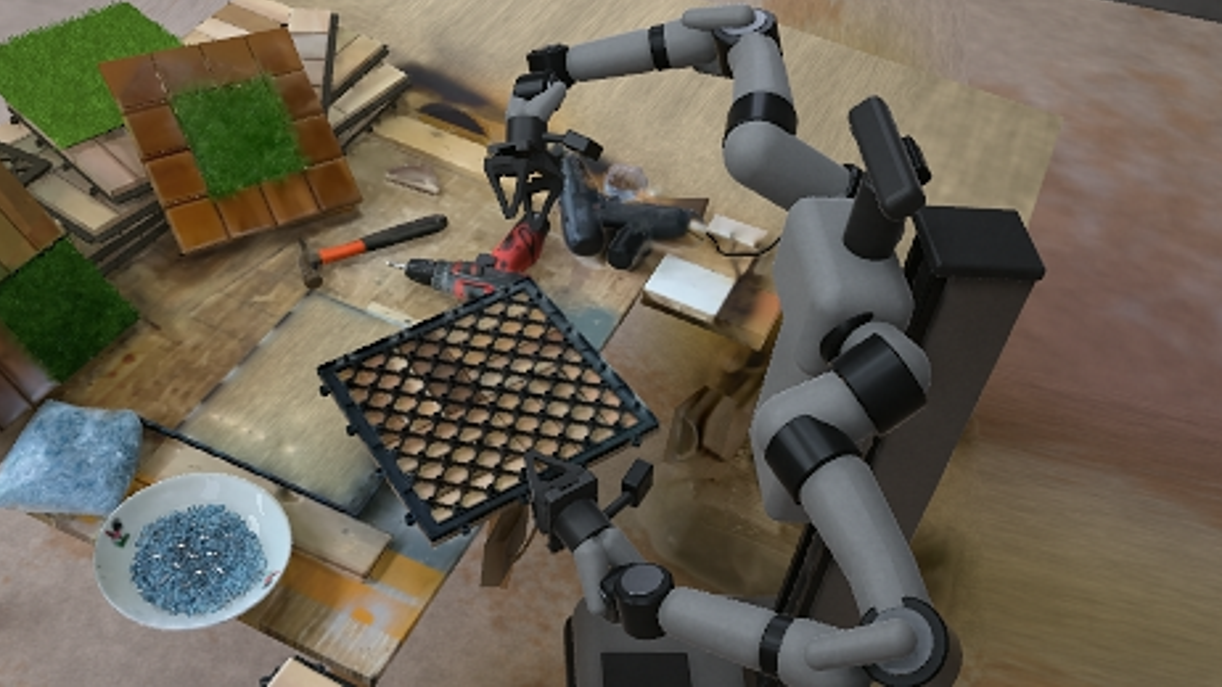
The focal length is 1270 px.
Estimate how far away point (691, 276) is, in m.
2.026
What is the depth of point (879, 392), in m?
1.311
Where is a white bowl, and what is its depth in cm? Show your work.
Position in the image: (181, 498)
Edges: (95, 552), (290, 552)
Size in pixels = 290 - 95 = 195 px
Actual size ~ 22.2 cm
Distance = focal length * actual size / size in pixels = 1270 * 22.2 / 195 = 144.6 cm
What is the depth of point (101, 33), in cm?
212.3
